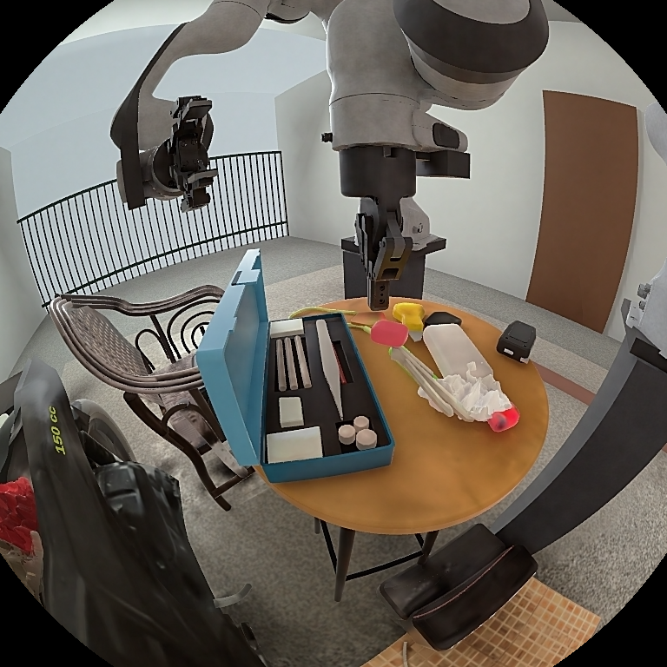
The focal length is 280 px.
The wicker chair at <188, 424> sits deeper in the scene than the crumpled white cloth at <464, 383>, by 0.53 m.
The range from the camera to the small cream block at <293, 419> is 0.18 m.
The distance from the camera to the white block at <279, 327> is 0.28 m.
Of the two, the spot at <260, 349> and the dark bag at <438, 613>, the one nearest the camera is the spot at <260, 349>.
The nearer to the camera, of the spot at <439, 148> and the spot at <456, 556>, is the spot at <439, 148>.
